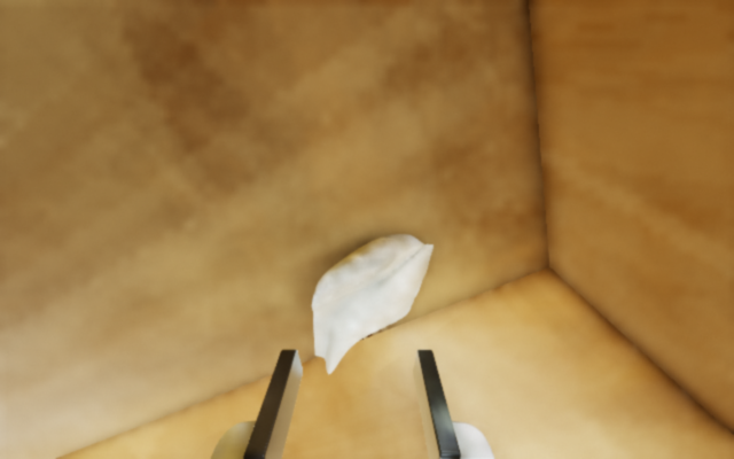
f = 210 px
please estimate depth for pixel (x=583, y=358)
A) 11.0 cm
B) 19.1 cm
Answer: A
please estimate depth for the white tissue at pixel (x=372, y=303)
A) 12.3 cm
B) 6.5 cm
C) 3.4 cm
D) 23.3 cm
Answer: A
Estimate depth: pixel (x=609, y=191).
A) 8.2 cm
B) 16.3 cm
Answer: A
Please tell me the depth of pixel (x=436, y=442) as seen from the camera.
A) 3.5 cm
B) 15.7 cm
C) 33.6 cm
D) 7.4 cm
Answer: D
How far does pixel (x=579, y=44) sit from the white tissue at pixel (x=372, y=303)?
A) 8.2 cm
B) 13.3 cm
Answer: B
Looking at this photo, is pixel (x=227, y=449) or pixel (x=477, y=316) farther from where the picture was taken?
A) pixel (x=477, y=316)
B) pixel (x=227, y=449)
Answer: A
